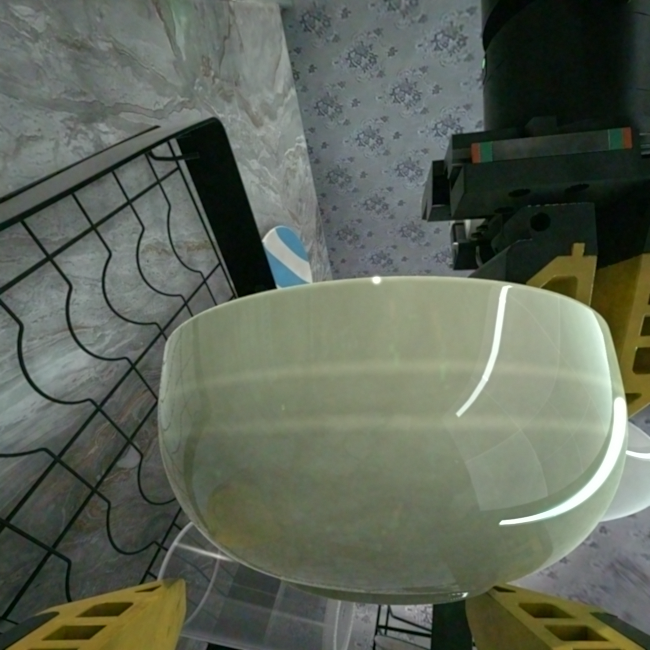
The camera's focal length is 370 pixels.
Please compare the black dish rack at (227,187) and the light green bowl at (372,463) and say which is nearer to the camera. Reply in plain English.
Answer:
Closer: the light green bowl
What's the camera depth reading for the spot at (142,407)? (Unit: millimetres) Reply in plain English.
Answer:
The spot at (142,407) sits about 304 mm away.
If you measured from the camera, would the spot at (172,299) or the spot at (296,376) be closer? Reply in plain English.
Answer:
Closer: the spot at (296,376)
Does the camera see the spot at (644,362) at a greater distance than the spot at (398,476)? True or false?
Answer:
True.
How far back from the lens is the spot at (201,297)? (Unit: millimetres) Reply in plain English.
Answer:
The depth is 372 mm.
